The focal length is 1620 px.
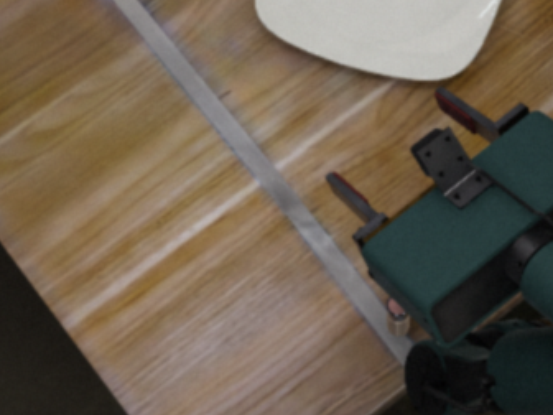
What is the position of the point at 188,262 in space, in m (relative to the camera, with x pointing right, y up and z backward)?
(-0.076, -0.047, -1.394)

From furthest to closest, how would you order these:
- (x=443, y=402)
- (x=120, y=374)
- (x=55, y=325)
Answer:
(x=55, y=325)
(x=120, y=374)
(x=443, y=402)

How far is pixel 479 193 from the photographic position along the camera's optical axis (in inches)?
40.06

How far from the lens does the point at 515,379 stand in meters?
1.05

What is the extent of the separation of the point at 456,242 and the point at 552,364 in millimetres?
100

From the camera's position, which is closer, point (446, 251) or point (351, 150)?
point (446, 251)

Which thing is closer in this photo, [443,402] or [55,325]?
[443,402]

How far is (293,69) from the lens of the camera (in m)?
1.44

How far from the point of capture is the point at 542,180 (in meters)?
1.01

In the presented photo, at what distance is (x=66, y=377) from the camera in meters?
2.29

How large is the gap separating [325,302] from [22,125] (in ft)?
1.03

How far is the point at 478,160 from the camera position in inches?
40.95

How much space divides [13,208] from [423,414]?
0.44 metres

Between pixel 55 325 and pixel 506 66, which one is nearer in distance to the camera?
pixel 506 66

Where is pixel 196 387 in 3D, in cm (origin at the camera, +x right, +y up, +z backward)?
(-6.7, -15.1, -136.2)

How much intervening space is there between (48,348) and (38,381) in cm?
4.9

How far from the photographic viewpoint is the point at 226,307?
138.1cm

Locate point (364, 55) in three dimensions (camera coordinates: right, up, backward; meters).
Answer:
(0.077, 0.133, -1.422)

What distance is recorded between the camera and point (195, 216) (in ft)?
4.61

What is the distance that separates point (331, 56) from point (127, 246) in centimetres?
24.3

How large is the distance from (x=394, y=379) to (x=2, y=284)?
1101mm

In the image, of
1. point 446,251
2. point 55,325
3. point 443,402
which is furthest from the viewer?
point 55,325

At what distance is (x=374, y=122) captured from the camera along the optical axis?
4.654 feet
